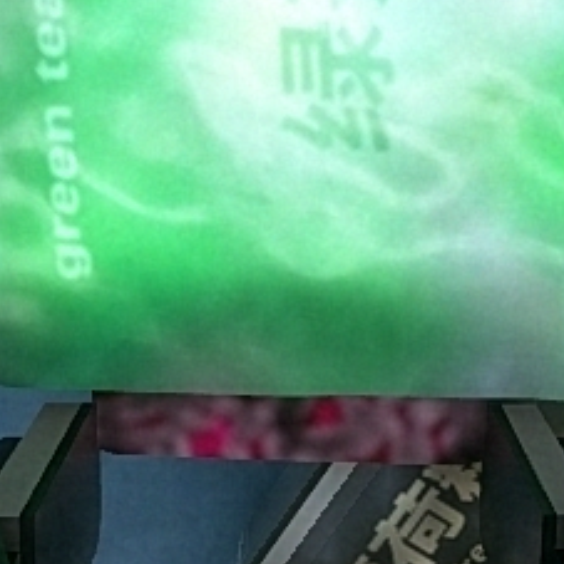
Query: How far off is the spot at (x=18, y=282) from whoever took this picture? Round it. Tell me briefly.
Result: The spot at (x=18, y=282) sits about 6 in away.
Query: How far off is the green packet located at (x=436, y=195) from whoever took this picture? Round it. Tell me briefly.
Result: The green packet located at (x=436, y=195) sits about 6 in away.
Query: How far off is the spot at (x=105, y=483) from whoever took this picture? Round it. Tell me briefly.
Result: The spot at (x=105, y=483) sits about 8 in away.
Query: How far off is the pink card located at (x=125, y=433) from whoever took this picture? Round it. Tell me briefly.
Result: The pink card located at (x=125, y=433) sits about 6 in away.
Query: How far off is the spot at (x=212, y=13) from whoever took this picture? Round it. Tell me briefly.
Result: The spot at (x=212, y=13) sits about 5 in away.
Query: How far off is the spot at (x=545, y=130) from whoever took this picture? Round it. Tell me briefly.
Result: The spot at (x=545, y=130) sits about 5 in away.
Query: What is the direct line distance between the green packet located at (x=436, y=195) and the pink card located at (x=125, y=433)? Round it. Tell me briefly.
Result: My estimate is 2 in.
